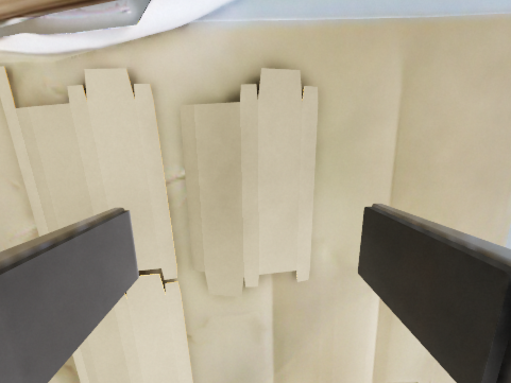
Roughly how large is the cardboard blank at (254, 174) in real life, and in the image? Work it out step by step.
Real size: about 11.6 cm
Edge pixels: (247, 83), (262, 274)
Apparent size = sqrt((262 - 247)^2 + (274 - 83)^2) = 192 px
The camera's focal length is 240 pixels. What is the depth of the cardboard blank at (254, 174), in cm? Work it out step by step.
Depth = focal length * real size / apparent size = 240 * 11.6 / 192 = 14.5 cm
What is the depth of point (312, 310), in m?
0.18
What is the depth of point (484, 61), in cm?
13.8
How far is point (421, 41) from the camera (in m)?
0.14
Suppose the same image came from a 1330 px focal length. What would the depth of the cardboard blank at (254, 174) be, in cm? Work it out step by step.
Depth = focal length * real size / apparent size = 1330 * 11.6 / 192 = 80.4 cm
